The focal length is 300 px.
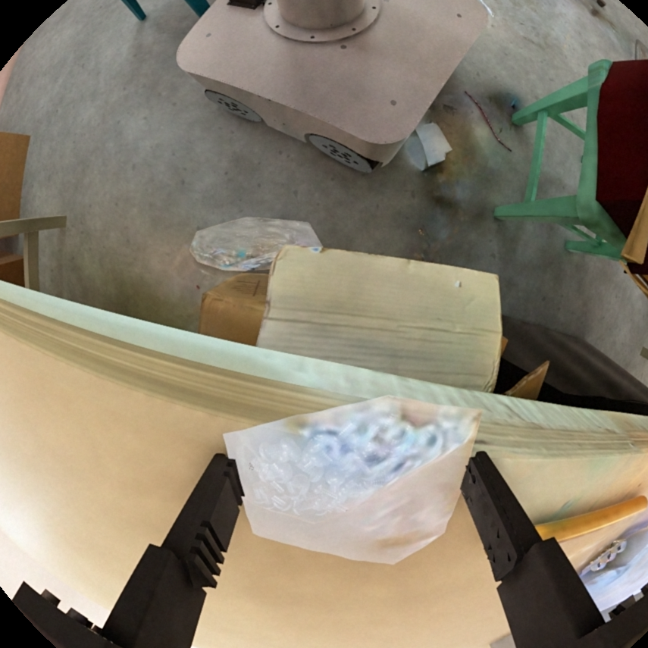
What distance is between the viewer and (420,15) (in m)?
0.37

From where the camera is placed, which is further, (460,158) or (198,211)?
(198,211)

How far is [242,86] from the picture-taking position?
453 mm

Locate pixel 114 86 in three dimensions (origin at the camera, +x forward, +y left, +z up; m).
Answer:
(0.672, 0.831, 0.914)

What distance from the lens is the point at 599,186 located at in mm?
314

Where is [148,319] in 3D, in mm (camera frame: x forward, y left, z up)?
(957, 647, 19)

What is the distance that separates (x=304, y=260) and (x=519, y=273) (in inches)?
34.12

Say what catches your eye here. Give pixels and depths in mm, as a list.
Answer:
- copper-orange tube (562, 535): 81 mm
- green stool (586, 208): 354 mm

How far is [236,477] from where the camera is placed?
0.256 feet

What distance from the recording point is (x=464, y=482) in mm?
75

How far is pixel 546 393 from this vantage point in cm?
42.6

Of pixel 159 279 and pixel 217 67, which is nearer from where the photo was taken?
pixel 217 67

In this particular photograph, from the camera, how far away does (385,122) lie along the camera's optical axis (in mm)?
467

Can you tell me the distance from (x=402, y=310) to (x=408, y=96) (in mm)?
467

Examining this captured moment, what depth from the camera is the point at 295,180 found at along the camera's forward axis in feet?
2.60

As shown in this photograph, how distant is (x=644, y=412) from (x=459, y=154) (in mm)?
916

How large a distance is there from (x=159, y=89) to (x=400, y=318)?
1.12m

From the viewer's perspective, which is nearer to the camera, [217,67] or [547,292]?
[217,67]
